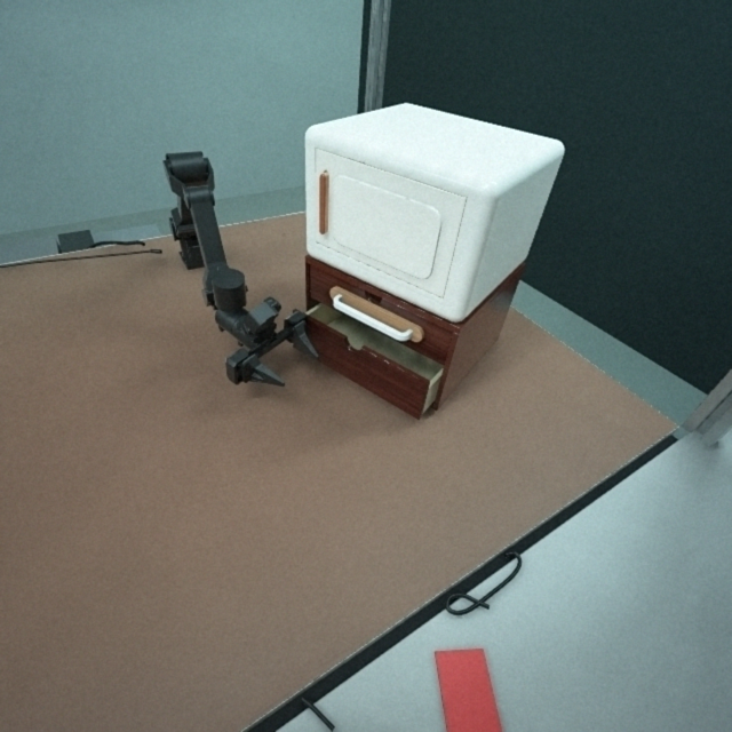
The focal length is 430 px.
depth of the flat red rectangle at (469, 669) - 54.4 cm
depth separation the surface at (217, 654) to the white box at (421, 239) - 12.9 cm
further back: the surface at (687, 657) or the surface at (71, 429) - the surface at (71, 429)
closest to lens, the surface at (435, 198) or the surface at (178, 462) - the surface at (435, 198)
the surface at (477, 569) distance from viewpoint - 64.3 cm
